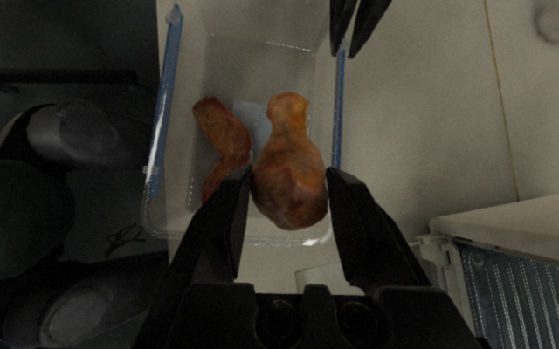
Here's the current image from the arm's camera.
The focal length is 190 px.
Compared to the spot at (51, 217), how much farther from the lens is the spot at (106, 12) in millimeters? 709
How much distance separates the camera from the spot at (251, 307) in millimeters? 24
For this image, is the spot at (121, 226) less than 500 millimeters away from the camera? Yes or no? No.
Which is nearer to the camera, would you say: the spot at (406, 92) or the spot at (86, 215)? spot at (406, 92)
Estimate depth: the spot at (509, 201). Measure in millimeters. 227
